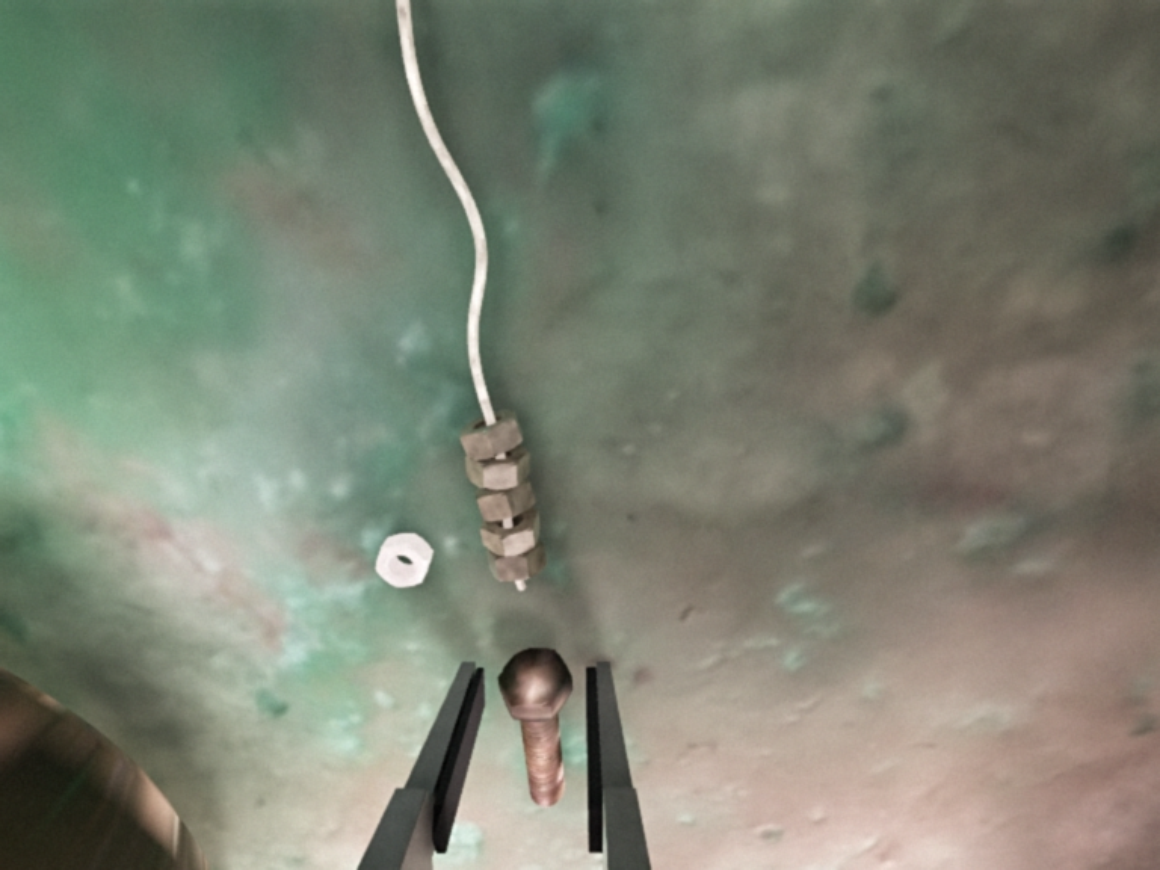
**Question:** Give your best guess for how wide the white hex nut located at (394, 574) is. Measure in mm.
**Answer:** 14 mm

**Question:** What is the distance between the camera and the long bolt (mm)?
**Answer:** 139 mm

**Question:** Give the depth of the white hex nut located at (394, 574) relative to the camera. Measure in mm.
**Answer:** 134 mm

